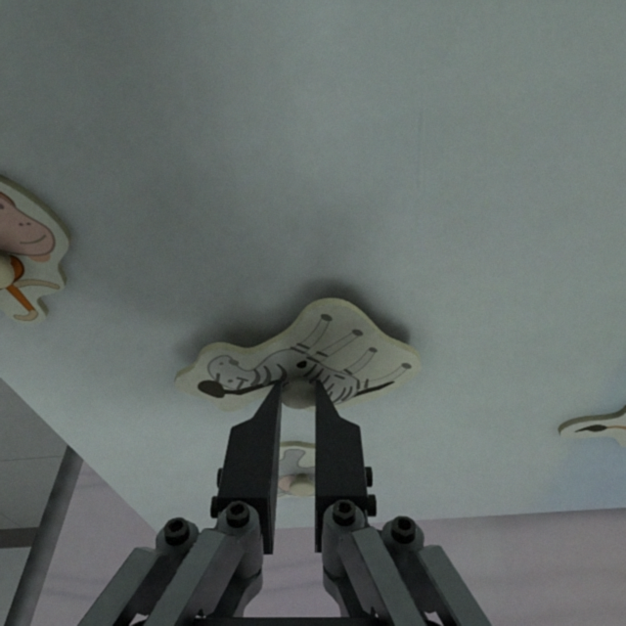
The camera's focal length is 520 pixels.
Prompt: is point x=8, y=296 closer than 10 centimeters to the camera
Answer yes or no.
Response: no

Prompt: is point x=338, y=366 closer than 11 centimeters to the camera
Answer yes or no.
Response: no

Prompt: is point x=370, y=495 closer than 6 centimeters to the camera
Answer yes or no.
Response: no

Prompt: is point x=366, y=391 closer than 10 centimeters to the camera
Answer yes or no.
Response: no

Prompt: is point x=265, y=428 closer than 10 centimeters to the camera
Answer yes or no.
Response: no

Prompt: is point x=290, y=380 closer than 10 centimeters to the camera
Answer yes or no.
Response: no

